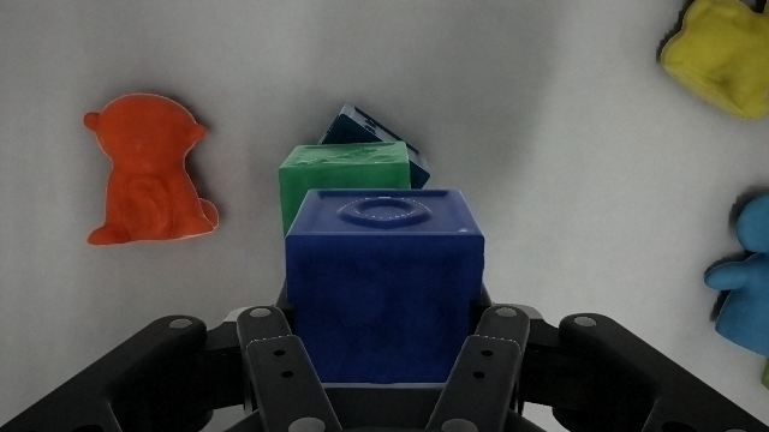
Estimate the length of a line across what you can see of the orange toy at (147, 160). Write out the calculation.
True size ≈ 7.8 cm
Opposite edges: (142, 93), (153, 241)
Size in pixels = √((153 - 142)² + (241 - 93)²) = 148 px
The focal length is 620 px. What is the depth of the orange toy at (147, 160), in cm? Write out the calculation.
Distance = focal length × true size / size in pixels = 620 × 7.8 / 148 = 32.7 cm
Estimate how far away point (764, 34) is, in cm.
31.2
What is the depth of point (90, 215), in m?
0.37
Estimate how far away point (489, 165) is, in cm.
36.0
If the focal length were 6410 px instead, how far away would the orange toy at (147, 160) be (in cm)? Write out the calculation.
Distance = focal length × true size / size in pixels = 6410 × 7.8 / 148 = 337.8 cm
